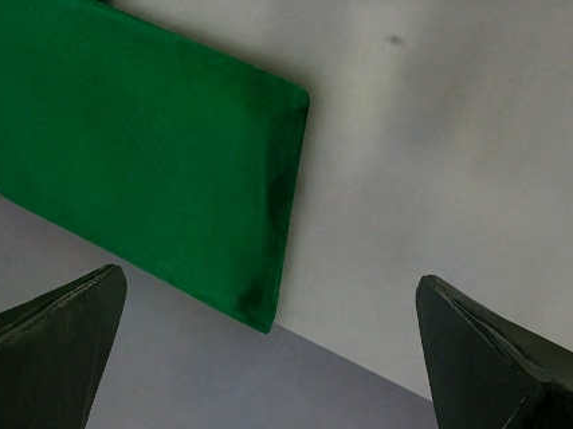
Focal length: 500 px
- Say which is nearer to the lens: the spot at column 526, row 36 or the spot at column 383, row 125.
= spot at column 526, row 36
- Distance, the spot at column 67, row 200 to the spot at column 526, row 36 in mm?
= 265
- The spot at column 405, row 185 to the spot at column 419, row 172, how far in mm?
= 9
